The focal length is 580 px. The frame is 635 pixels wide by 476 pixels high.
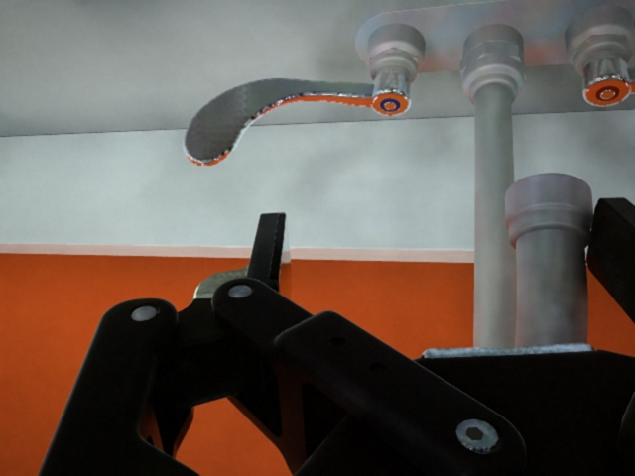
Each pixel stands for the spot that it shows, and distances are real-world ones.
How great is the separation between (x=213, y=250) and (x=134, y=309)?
291mm

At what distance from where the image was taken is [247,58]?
0.38 metres

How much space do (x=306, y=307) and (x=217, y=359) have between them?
0.869 ft

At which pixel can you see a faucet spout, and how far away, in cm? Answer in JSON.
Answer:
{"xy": [527, 304], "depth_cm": 15.2}

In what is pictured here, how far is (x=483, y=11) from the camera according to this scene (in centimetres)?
29.2

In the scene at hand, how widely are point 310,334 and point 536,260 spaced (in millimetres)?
83

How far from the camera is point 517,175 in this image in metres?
0.37

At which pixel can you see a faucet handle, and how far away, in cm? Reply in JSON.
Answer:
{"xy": [215, 118], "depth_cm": 29.8}

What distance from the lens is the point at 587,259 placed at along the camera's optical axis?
16.3 cm

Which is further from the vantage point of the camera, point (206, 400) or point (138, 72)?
point (138, 72)

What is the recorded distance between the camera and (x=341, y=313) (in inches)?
14.57

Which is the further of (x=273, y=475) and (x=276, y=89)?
(x=273, y=475)

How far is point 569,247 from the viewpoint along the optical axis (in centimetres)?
15.2

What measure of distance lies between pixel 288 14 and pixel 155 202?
0.17 m

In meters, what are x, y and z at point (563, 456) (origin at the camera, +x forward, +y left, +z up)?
(0.079, -0.033, -0.030)

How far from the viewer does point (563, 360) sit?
97 mm

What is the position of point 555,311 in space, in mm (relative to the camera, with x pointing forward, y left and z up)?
(147, -60, -19)

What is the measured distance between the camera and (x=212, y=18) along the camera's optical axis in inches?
13.77

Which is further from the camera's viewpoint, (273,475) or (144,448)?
(273,475)
